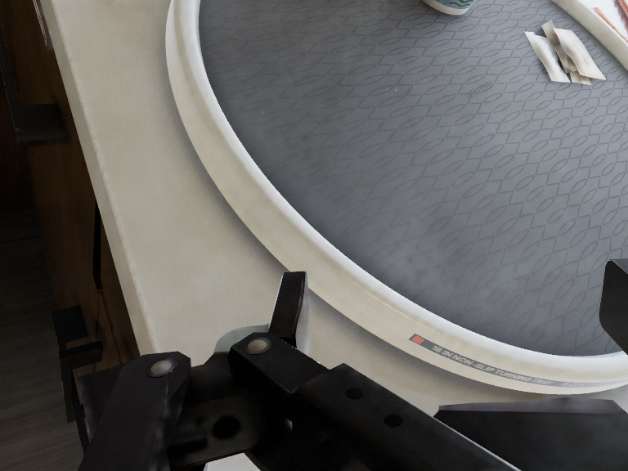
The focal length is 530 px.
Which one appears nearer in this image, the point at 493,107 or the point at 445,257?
the point at 445,257

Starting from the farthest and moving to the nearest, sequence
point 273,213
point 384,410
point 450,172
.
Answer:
1. point 450,172
2. point 273,213
3. point 384,410

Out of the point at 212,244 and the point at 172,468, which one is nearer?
the point at 172,468

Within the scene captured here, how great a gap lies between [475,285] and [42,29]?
385 millimetres

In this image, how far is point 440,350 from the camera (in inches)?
10.34

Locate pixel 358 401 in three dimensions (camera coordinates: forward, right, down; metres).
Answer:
(0.086, 0.007, 0.027)

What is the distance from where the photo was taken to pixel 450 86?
38.7cm

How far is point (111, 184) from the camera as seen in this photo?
27.8 centimetres

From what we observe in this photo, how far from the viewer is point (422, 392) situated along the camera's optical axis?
0.275 meters

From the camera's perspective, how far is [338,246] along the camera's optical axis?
0.276 meters

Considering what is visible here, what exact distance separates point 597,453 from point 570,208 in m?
0.315

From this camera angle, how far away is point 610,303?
147mm

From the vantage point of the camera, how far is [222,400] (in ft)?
0.348

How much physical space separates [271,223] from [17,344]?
0.954 metres

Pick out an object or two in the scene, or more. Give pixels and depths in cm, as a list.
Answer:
- sachet (551, 59): 45.7 cm

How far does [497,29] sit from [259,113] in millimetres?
267

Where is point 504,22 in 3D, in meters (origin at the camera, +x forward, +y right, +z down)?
(0.468, 0.171, -0.191)

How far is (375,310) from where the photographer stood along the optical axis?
25.9cm
